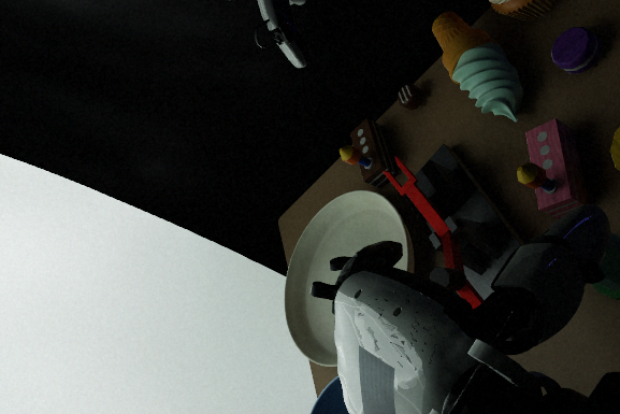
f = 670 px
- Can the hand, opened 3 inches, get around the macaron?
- yep
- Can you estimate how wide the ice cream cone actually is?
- roughly 2.2 inches
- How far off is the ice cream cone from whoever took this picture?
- roughly 25.1 inches
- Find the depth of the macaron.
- roughly 23.5 inches
